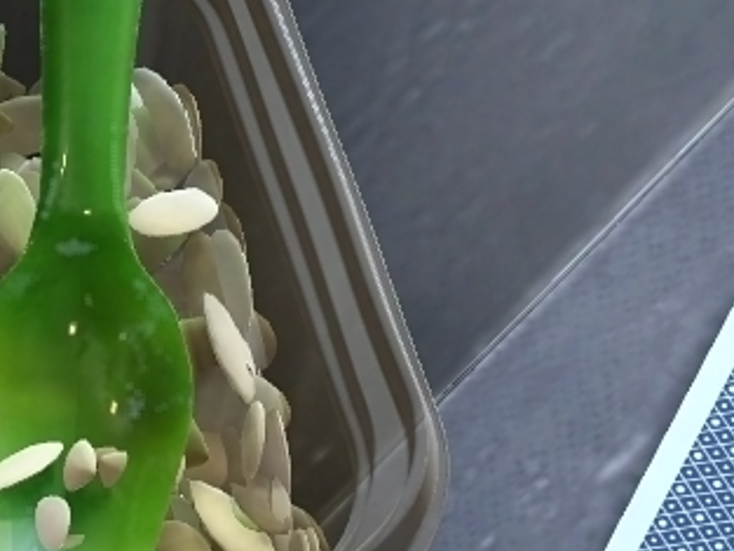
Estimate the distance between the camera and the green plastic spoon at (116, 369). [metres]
0.910
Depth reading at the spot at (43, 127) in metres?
0.912
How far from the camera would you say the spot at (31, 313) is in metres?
0.910
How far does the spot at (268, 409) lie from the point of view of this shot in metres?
0.921
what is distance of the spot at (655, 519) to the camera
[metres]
0.948
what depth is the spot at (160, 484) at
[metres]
0.901
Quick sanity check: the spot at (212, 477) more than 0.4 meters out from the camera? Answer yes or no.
Yes.
